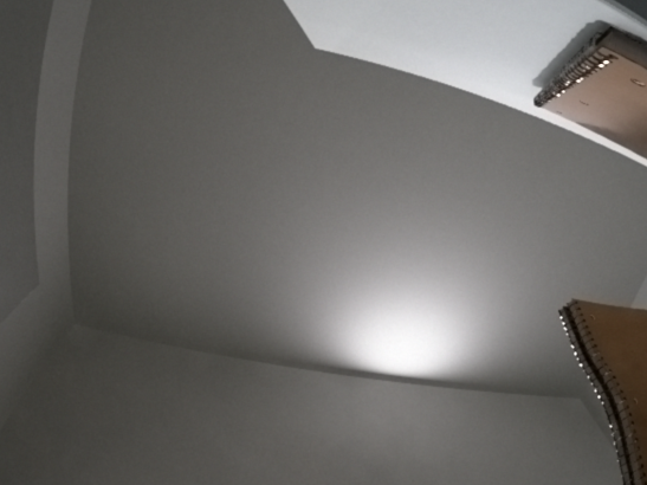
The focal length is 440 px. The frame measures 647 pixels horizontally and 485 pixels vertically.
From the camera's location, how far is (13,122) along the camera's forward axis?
4.599 feet

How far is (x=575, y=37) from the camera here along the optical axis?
0.142m

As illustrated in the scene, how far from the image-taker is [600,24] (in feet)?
0.370

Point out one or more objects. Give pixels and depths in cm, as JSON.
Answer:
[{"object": "spiral notebook", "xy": [628, 478], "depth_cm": 26.2}, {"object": "brown spiral book", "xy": [640, 120], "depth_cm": 18.1}]

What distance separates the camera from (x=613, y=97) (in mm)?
169

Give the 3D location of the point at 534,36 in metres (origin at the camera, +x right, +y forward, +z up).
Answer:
(0.092, 0.171, 0.099)

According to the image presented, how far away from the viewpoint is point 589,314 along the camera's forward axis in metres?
0.391

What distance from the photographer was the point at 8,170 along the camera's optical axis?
57.01 inches

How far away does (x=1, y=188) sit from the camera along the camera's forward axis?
4.665 feet

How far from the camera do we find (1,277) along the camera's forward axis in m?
1.503

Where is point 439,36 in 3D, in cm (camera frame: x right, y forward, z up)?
(7.3, 26.8, 14.3)
